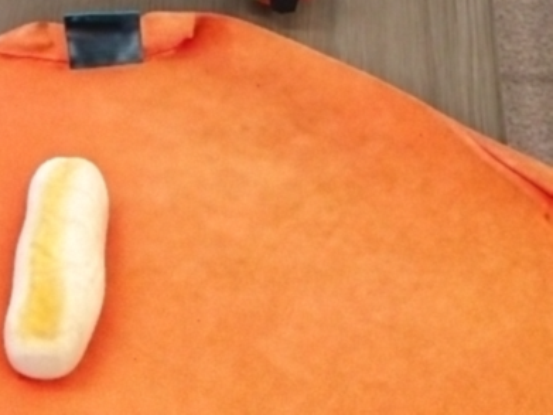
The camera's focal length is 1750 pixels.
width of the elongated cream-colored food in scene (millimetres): 34
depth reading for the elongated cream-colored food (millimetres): 649
